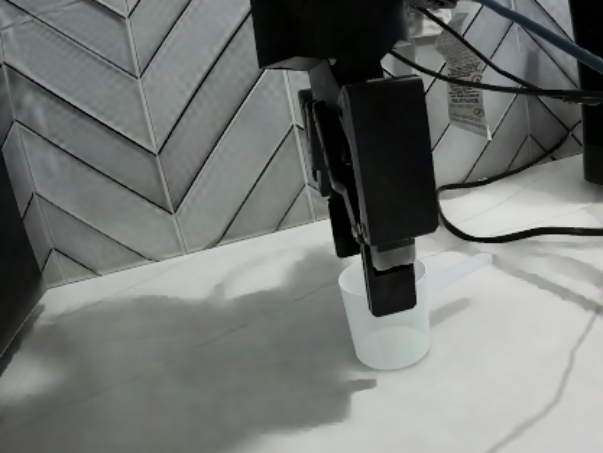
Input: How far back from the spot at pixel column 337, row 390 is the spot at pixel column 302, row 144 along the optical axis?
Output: Around 24.3 cm, I think.
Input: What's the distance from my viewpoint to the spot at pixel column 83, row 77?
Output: The depth is 40.3 cm.
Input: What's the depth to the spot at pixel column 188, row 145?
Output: About 44.4 cm.
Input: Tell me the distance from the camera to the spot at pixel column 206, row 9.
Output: It's roughly 40.6 cm from the lens.
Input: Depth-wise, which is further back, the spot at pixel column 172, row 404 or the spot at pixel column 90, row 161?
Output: The spot at pixel column 90, row 161 is more distant.
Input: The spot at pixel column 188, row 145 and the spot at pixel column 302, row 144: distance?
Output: It's about 12.1 cm.
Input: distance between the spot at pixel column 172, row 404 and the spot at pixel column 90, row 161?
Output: Best guess: 29.8 cm.
